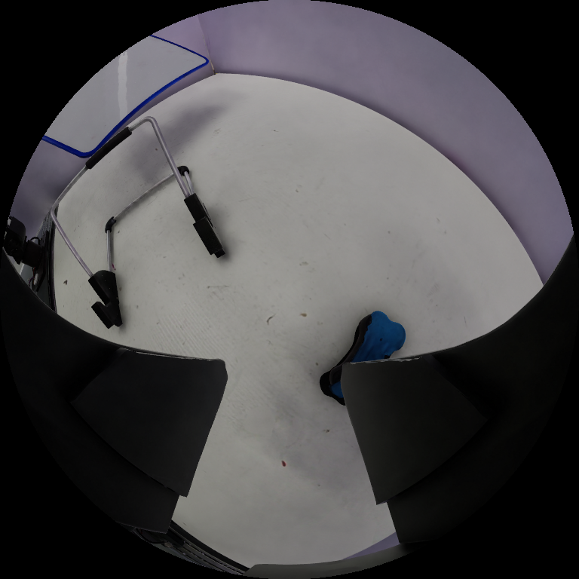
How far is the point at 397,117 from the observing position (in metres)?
0.236

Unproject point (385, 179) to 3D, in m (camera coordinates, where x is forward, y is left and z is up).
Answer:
(0.200, -0.118, 0.135)

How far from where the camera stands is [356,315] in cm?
16.4

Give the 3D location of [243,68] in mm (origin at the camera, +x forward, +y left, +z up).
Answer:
(328, 140, 680)

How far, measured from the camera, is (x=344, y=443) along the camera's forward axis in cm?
13.6

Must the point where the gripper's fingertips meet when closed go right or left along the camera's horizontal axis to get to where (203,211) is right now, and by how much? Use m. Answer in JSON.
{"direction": "left", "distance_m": 0.079}

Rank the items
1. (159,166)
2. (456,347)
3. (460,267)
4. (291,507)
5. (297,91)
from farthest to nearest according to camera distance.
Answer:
(297,91) → (159,166) → (460,267) → (291,507) → (456,347)

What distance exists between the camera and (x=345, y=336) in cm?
16.1

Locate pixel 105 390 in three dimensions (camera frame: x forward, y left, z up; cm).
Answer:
(2.1, 3.2, -1.7)

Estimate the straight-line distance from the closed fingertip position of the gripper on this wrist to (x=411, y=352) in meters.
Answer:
0.136

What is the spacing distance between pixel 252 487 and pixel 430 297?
26.1 cm

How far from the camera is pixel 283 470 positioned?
132 mm

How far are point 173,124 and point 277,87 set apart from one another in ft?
0.813

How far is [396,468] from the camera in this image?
0.030m

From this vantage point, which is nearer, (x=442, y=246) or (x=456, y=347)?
(x=456, y=347)

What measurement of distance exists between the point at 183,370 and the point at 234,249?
0.498 feet

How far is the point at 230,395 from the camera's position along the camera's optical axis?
15.3 centimetres

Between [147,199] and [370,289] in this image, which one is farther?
[147,199]

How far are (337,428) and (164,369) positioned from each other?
160 millimetres

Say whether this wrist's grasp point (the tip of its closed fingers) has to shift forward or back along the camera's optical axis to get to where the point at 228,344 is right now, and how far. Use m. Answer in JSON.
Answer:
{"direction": "forward", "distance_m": 0.079}

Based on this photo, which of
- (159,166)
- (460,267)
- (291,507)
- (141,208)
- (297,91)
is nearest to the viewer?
(291,507)

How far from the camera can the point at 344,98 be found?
264mm

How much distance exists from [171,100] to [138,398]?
0.748 meters

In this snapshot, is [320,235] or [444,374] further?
[320,235]

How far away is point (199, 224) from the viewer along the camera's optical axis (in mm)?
152

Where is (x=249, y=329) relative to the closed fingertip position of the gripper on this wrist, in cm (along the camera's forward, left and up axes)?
(8.2, 3.1, -0.3)

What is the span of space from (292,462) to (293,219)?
234mm
